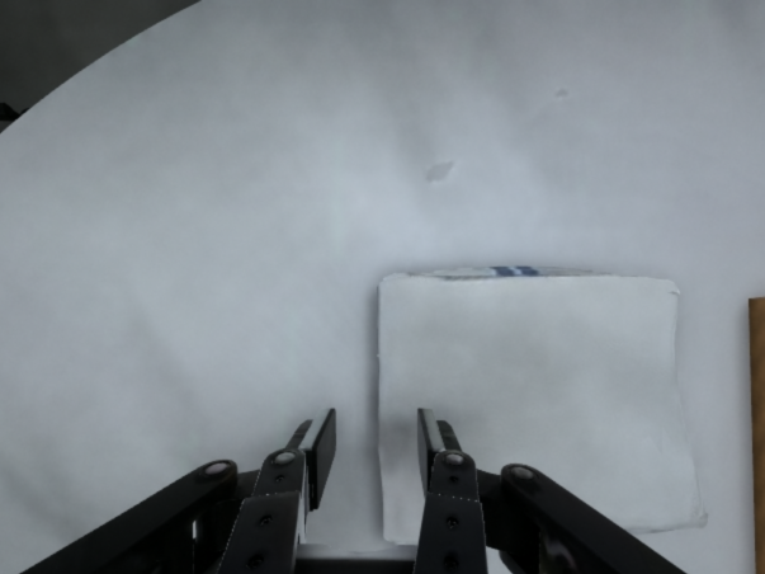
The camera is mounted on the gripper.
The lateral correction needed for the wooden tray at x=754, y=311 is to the right.
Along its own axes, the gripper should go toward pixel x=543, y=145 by 9.4 cm to the right and 14.6 cm up.
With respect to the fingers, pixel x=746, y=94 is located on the right.
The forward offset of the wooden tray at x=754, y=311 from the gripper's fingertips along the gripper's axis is 5.8 cm.
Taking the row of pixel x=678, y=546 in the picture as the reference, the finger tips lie above it.
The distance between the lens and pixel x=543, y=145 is 16.6 cm.
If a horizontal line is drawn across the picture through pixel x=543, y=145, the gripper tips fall below it.
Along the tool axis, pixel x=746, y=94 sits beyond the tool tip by 6.0 cm.
